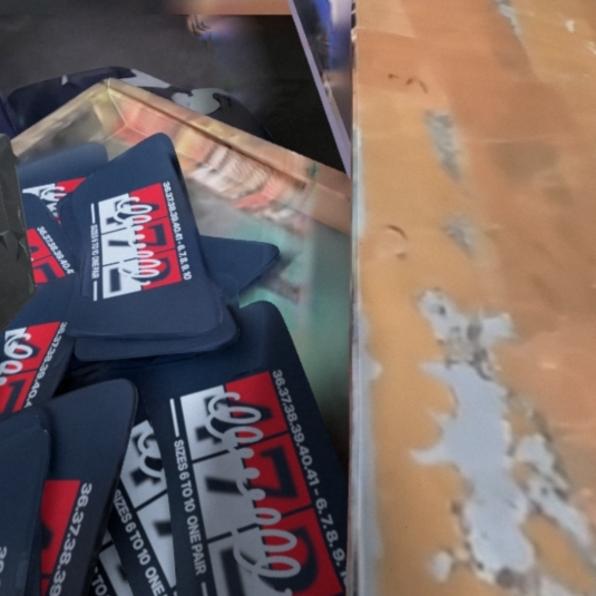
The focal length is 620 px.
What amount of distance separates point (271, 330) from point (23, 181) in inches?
11.21

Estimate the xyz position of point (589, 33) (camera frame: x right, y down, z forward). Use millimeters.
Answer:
(157, -142, 327)

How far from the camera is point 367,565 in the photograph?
0.541ft

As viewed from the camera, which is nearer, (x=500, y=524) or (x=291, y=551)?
(x=500, y=524)

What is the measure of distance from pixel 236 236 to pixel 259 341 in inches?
4.77

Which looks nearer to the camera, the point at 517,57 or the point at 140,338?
the point at 517,57

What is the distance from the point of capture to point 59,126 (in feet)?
1.806

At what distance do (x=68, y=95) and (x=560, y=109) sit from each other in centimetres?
158.0

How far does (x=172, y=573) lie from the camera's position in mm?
271

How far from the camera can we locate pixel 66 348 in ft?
1.153

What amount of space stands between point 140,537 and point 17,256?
220mm

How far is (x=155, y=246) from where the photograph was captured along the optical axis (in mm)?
429

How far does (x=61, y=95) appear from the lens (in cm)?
162.2

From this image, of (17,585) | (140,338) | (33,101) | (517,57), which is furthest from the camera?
(33,101)

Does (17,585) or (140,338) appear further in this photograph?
(140,338)

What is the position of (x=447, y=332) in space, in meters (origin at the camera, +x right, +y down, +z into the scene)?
(0.050, 0.012, 0.210)

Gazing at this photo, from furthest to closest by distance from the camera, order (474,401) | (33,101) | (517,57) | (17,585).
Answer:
(33,101) > (517,57) > (17,585) > (474,401)

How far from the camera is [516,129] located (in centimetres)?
27.7

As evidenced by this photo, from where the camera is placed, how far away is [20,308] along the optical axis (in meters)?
0.093

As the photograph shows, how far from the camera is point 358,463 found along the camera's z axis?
0.598ft

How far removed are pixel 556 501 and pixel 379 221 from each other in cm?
11.8

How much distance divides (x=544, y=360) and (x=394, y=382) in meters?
0.050

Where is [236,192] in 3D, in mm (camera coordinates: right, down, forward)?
(-47, -82, 481)
